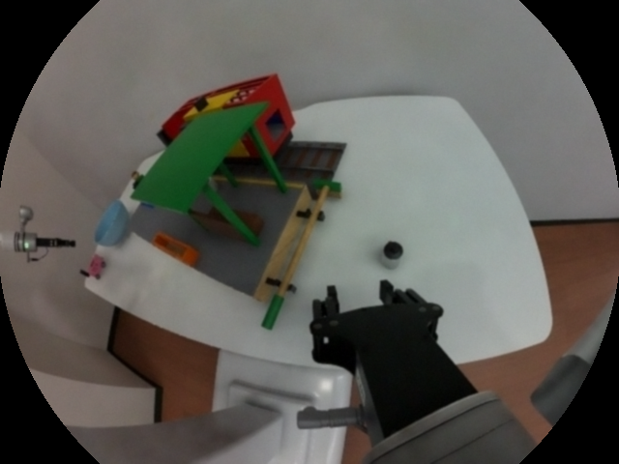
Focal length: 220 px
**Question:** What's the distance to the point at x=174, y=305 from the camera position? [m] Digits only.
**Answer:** 0.315

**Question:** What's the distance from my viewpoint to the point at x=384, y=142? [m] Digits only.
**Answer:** 0.380

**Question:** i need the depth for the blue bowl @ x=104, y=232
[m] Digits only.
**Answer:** 0.461

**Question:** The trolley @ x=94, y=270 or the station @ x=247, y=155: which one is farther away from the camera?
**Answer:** trolley

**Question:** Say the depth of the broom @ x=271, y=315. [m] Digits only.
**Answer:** 0.230

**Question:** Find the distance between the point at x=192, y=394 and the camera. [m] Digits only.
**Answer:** 0.856

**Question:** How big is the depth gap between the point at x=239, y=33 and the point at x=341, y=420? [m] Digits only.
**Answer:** 0.284

